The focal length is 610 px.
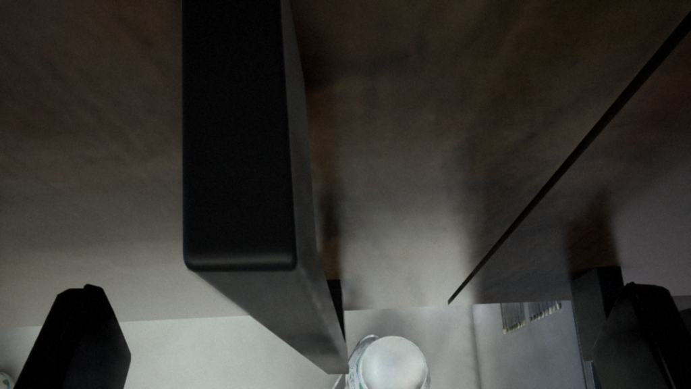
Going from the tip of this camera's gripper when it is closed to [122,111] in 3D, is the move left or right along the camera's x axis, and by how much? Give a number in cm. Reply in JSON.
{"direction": "left", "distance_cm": 3.8}

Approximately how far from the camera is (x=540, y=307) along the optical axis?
57.1cm

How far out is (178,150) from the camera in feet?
0.368

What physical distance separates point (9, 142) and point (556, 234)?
0.474 feet

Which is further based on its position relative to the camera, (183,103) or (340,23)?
(340,23)

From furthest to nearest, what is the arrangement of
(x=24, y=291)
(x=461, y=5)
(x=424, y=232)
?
1. (x=24, y=291)
2. (x=424, y=232)
3. (x=461, y=5)

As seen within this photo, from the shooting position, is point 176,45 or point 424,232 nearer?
point 176,45

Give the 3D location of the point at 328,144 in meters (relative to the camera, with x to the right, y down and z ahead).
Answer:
(-0.003, -0.009, 0.113)

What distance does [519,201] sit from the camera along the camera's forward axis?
15.1cm

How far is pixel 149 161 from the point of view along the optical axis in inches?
4.57

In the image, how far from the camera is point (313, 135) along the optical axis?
108mm

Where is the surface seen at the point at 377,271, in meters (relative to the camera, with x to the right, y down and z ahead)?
(0.012, 0.029, 0.225)

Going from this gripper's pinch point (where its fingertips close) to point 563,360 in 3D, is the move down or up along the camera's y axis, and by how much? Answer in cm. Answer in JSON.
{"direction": "down", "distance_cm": 12.6}

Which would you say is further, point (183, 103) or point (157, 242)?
point (157, 242)

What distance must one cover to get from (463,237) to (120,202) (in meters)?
0.098

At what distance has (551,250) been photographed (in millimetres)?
202

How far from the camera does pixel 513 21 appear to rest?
0.256 feet

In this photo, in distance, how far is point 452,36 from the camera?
81mm

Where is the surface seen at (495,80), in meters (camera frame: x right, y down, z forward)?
(0.023, -0.017, 0.092)

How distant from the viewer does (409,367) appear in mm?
548

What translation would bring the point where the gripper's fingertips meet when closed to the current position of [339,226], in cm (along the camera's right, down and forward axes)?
(-0.5, -0.4, 4.9)

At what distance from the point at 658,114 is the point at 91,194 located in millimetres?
114

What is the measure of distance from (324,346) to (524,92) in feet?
0.203

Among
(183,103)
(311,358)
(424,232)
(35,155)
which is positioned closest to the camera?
(183,103)

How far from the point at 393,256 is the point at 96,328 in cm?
11.9

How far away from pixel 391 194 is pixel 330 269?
0.267ft

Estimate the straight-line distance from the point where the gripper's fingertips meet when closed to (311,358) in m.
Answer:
0.049
